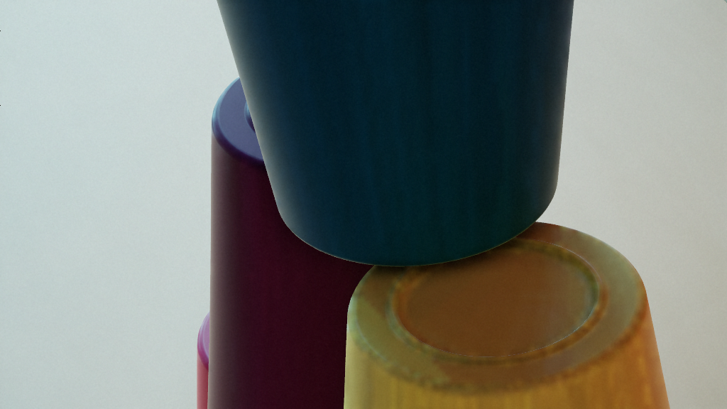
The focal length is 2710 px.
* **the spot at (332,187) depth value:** 49.5 centimeters
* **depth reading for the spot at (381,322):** 49.1 centimeters
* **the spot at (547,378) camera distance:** 47.3 centimeters
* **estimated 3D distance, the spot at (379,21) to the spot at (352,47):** 0.8 centimeters
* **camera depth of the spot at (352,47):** 47.1 centimeters
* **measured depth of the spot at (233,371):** 57.2 centimeters
